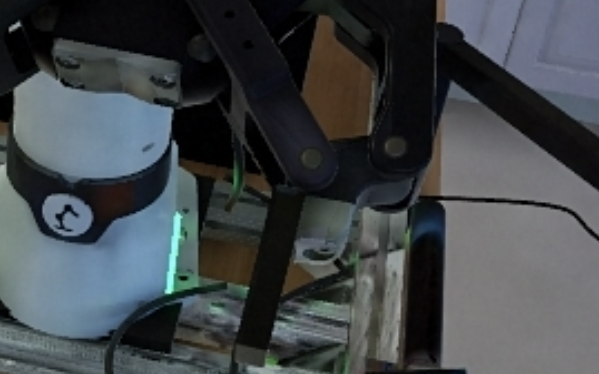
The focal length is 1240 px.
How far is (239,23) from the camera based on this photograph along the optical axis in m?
0.29

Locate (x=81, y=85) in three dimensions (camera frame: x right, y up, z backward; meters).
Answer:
(-0.055, 0.025, -0.309)

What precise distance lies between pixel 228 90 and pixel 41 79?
19.69 inches

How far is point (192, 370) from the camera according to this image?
0.91m

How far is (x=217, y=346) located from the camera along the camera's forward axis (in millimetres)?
984

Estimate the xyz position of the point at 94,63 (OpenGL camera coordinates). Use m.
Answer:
(-0.049, 0.029, -0.294)

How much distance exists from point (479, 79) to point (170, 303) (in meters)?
0.30

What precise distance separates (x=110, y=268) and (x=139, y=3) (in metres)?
0.60

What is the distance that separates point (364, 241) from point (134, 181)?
0.903ft

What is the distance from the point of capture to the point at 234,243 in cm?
108.4

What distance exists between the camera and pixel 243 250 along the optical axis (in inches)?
42.49

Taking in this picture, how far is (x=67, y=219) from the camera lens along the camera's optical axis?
2.761ft

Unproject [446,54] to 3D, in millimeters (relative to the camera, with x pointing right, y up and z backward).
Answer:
(116, 105, -1005)

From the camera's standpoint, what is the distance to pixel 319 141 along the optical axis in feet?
0.93

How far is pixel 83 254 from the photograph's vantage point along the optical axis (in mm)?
869

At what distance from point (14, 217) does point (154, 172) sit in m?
0.11

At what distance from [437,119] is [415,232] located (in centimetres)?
9.8

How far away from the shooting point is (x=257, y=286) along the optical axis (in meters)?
0.27
